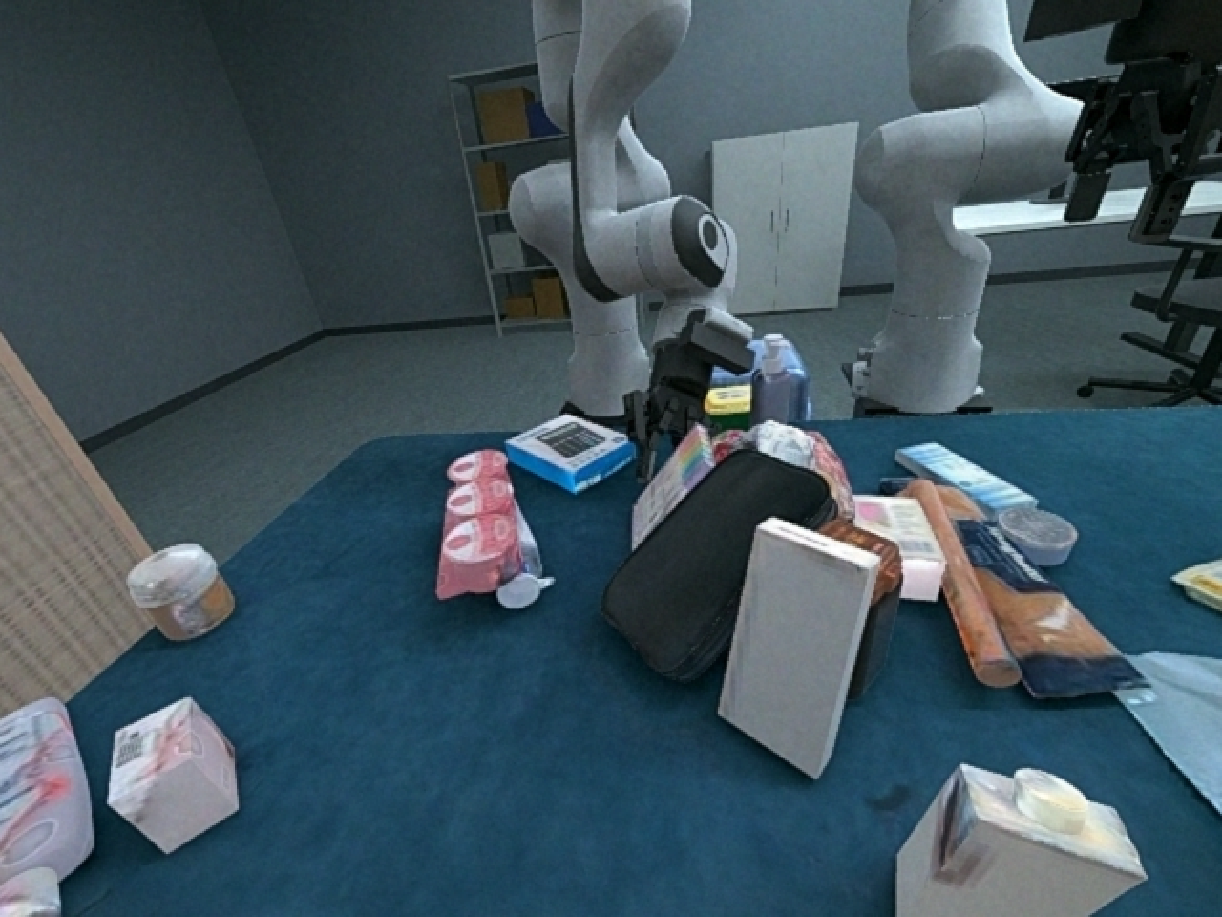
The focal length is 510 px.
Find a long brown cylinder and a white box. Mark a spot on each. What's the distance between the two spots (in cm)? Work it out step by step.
Long brown cylinder: pixel (993, 671), depth ≈ 36.8 cm
White box: pixel (783, 589), depth ≈ 34.8 cm
Difference across the image ≈ 17.2 cm
Depth difference = 36.8 - 34.8 = 2.0 cm
Straight-line distance = sqrt(difference across the image^2 + depth difference^2) = sqrt(17.2^2 + 2.0^2) = 17.3 cm
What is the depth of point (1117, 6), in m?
0.318
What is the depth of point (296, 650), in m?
0.502
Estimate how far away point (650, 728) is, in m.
0.390
